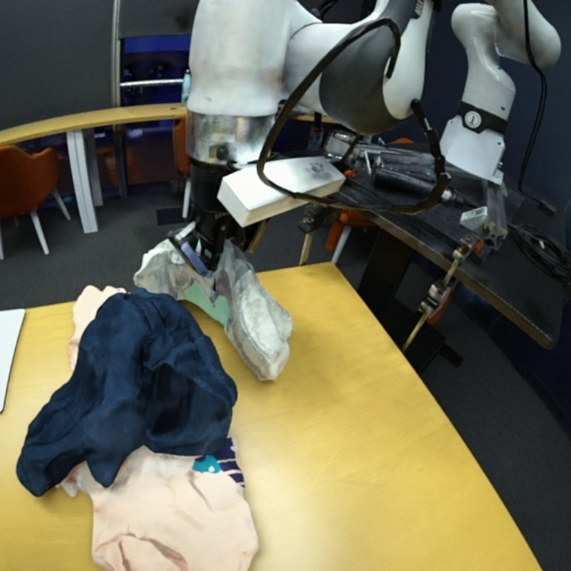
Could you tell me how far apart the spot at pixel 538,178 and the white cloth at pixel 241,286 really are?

roughly 161.2 cm

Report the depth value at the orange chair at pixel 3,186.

roughly 108.2 cm

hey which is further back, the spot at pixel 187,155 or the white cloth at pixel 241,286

the spot at pixel 187,155

